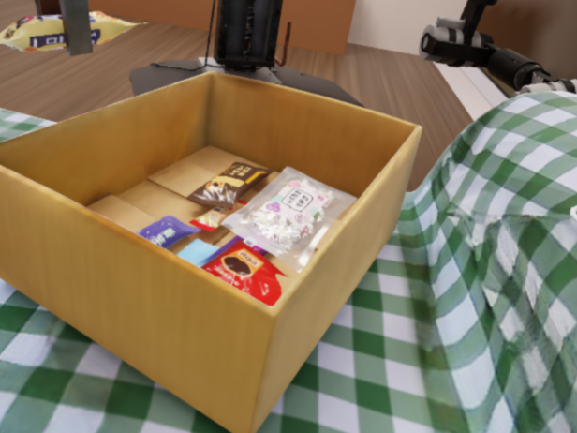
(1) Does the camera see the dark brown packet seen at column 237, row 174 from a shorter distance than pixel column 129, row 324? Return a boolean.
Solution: False
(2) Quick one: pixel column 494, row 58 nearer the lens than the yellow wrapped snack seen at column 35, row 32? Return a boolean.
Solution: False
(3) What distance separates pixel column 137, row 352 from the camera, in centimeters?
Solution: 35.0 cm.
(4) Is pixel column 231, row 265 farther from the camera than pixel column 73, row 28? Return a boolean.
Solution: True
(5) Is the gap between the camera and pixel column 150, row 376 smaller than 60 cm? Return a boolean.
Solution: True
